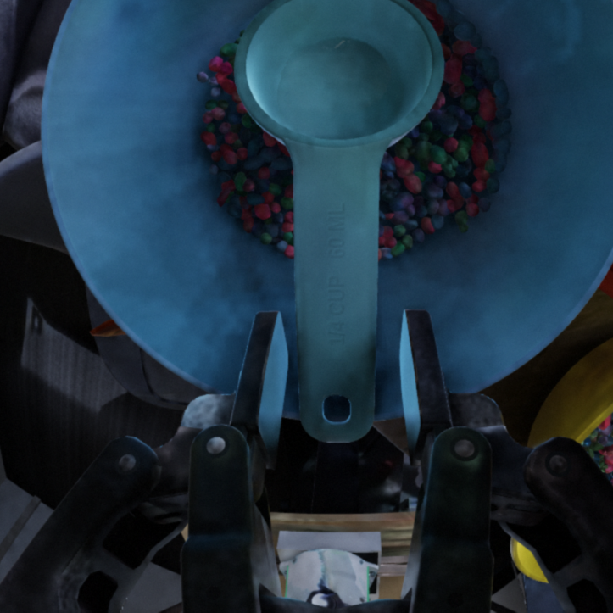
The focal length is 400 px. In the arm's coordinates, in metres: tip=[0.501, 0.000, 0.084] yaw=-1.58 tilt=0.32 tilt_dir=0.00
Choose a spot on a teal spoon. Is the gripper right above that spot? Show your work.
Teal spoon: pixel (325, 56)
Where the gripper would land: (348, 276)
Offset right in the picture: about -0.009 m
Offset up in the picture: about 0.086 m
Picture right, in the arm's axes = (cos(yaw), sin(yaw)) = (cos(-1.58), sin(-1.58)) = (-0.009, -1.000)
Picture up, in the arm's axes = (-sin(yaw), cos(yaw)) = (1.000, -0.009)
Move = offset right * picture right + offset up * picture up = -0.009 * (-0.009, -1.000) + 0.086 * (1.000, -0.009) = (0.086, 0.008) m
Goal = tip + move = (0.501, 0.000) + (0.086, 0.008) = (0.587, 0.008) m
Distance to move = sqrt(0.086^2 + 0.008^2) = 0.086 m
Lined up (within 0.02 m)? 0.086 >= 0.02, so no
